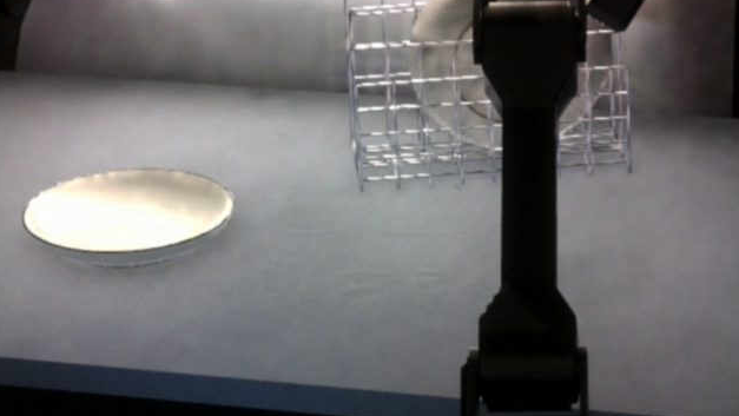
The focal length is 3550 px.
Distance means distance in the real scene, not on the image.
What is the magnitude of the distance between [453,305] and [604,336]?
137 millimetres

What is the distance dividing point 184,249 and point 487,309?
0.498 m

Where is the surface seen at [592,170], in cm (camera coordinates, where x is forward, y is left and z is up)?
(309.1, -19.4, 3.3)

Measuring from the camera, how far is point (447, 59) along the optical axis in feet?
10.143

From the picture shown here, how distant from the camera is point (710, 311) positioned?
282.9cm

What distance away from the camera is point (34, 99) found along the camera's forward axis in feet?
10.943

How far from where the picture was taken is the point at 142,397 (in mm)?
2792

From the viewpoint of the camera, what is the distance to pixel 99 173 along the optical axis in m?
3.078

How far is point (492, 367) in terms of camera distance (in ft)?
8.142

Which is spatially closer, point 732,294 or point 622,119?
point 732,294

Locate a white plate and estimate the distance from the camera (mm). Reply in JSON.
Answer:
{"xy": [137, 235], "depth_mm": 3009}

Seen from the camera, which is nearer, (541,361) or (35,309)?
(541,361)

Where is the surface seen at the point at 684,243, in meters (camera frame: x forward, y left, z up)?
(2.955, -0.262, -0.029)

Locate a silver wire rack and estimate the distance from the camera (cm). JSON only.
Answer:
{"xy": [352, 97], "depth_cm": 313.2}

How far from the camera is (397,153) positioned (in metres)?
3.072

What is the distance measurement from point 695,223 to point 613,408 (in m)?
0.354

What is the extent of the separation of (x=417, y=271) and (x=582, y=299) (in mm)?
150

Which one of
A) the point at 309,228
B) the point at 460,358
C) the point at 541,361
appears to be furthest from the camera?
the point at 309,228

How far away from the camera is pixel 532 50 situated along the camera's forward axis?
8.484ft
